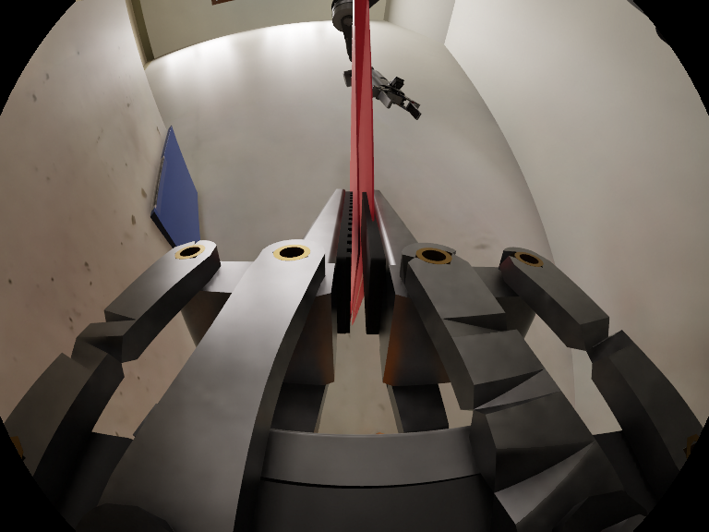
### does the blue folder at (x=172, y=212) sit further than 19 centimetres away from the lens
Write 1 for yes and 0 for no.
1

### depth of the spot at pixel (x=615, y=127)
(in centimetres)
About 39 centimetres.

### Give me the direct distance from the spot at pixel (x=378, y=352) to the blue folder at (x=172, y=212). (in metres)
~0.50 metres

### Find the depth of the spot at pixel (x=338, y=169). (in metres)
Roughly 0.79 metres from the viewpoint.

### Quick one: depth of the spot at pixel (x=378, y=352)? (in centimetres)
53 centimetres or so.

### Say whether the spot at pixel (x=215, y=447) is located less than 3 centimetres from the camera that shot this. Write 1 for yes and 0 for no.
1

